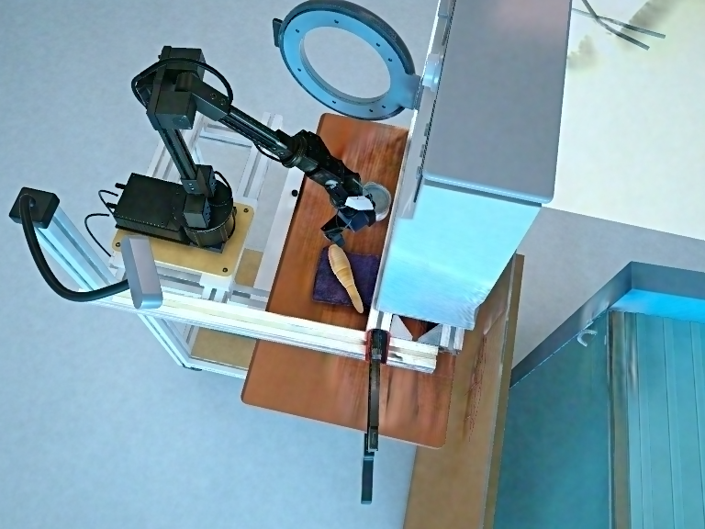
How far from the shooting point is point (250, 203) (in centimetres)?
114.2

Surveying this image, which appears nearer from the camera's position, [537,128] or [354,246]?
[537,128]

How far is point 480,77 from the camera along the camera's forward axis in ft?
2.390

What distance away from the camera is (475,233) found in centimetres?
75.4

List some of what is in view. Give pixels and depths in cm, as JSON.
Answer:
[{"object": "beige tapered cylinder", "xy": [346, 278], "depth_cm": 110.5}, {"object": "washing machine door", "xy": [334, 48], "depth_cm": 104.0}]

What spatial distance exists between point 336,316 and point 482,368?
0.266 metres

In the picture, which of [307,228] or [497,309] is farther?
[307,228]

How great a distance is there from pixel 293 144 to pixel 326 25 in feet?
0.820

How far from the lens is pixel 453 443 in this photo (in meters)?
1.168

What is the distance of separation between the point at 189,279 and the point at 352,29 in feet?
1.710

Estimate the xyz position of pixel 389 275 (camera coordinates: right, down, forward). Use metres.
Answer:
(0.055, 0.015, 0.924)

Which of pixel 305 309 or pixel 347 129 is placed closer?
pixel 305 309

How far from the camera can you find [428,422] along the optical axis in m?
1.048

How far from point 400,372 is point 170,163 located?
1.911 feet

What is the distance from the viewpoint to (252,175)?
46.98 inches

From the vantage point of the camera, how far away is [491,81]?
2.385 feet

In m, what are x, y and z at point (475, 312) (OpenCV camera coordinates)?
(0.198, 0.078, 1.020)

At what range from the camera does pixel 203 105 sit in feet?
2.542
